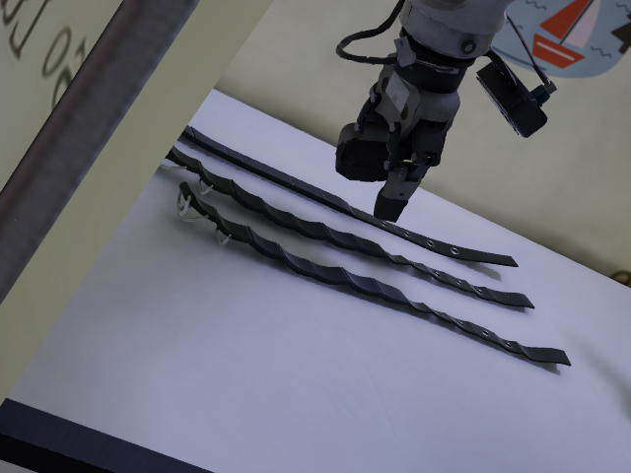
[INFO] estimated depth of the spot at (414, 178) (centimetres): 150
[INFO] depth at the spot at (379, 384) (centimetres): 140
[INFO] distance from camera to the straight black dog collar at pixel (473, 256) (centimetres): 172
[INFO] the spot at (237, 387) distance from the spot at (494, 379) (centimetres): 34
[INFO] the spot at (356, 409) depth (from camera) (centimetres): 135
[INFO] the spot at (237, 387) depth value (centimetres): 127
